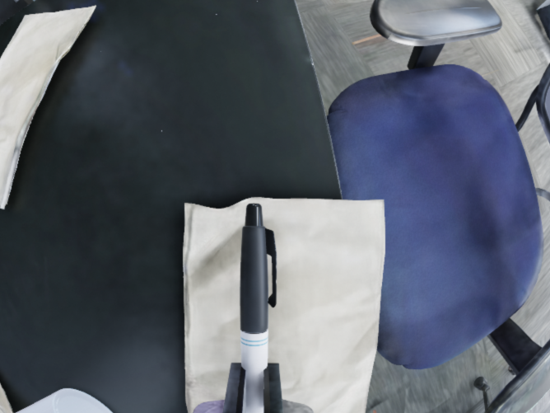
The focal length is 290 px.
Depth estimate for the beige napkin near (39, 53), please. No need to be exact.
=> 17 centimeters
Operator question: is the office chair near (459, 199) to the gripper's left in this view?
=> no
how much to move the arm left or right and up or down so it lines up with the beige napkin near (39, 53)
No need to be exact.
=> left 18 centimeters; up 19 centimeters
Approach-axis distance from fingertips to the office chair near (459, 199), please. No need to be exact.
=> 27 centimeters
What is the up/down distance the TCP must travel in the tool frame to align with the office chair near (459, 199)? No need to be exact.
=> up 5 centimeters
